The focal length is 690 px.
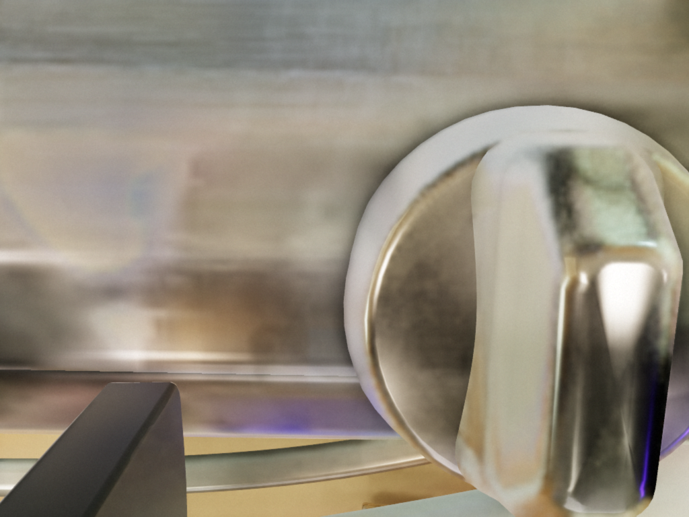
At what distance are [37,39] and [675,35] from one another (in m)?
0.083

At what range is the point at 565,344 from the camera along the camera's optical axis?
0.062 metres

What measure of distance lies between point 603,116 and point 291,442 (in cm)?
93.1

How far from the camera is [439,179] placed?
7.8cm

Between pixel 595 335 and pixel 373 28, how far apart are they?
0.051 metres

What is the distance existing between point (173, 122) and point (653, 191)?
57 mm

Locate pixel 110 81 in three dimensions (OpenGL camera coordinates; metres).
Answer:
(-0.030, 0.023, -0.089)

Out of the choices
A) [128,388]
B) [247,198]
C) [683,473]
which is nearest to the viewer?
[128,388]

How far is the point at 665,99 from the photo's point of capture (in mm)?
90

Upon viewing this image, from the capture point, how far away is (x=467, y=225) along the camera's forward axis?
0.078 metres

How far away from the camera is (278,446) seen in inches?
38.09

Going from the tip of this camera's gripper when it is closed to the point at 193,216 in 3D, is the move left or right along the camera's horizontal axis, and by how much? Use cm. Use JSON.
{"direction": "left", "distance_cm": 3.2}

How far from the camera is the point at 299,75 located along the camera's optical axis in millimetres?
90

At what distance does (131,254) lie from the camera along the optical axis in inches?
3.45

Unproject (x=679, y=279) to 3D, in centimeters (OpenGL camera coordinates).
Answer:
(2.9, -0.2, -6.0)

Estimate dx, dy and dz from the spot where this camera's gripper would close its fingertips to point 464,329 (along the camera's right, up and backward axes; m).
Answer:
(0.001, 0.014, -0.001)

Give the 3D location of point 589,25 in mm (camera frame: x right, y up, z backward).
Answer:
(32, 31, -91)

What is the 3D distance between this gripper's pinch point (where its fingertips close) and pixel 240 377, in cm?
3.1

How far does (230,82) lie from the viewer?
9.0 cm

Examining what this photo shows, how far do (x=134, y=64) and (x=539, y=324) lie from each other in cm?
6.0

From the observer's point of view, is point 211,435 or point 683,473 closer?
point 211,435

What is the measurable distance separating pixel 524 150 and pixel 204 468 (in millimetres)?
390

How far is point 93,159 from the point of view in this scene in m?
0.088

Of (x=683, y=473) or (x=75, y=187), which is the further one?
(x=683, y=473)

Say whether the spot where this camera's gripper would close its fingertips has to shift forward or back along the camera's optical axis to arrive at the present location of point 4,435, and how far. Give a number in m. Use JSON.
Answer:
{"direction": "forward", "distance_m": 0.893}

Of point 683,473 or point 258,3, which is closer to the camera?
point 258,3

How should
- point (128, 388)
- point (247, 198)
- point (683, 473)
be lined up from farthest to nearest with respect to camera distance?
point (683, 473) > point (247, 198) > point (128, 388)
